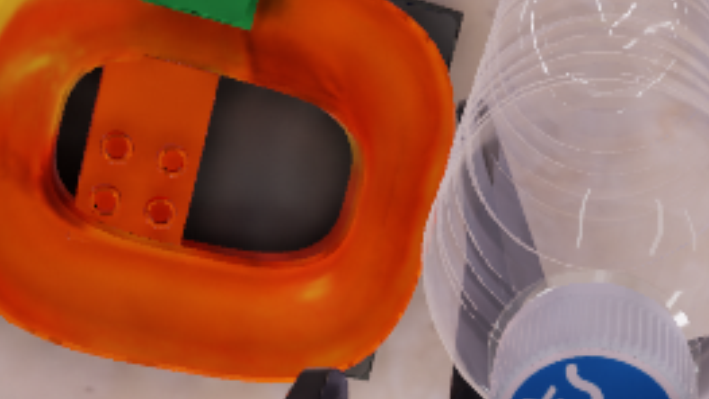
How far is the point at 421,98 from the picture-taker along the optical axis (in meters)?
0.416

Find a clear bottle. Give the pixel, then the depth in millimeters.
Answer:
(591, 25), 256 millimeters

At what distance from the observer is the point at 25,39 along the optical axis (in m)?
0.394

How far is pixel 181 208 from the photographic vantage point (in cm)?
40.6

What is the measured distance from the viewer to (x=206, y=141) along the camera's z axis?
416 millimetres

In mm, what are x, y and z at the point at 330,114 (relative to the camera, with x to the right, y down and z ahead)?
(-7, -26, 421)

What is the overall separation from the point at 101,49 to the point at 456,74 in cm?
11.5

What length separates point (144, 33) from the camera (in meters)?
0.399

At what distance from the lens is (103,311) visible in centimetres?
40.9

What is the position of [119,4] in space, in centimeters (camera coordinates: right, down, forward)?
(-6.7, -5.6, 39.8)

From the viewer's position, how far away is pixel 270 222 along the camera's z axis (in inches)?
16.69

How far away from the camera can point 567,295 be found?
18.7cm
